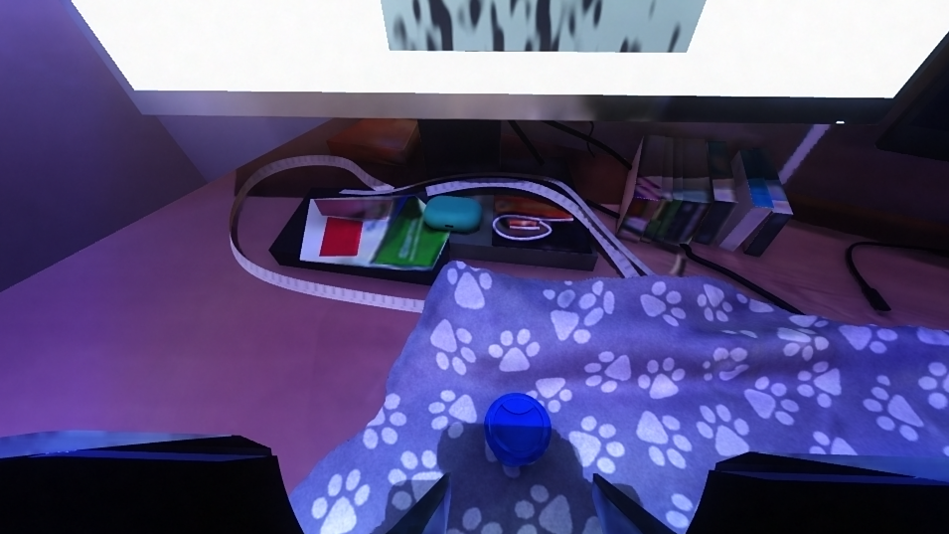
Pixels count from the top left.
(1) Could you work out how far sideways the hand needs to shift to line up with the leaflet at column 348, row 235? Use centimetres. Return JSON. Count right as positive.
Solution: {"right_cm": -16.0}
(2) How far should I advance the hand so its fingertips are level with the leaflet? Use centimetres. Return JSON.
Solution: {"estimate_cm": 19.7}
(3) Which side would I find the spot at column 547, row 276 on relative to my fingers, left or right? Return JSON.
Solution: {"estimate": "right"}
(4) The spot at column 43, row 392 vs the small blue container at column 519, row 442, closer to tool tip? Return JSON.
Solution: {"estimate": "small blue container"}
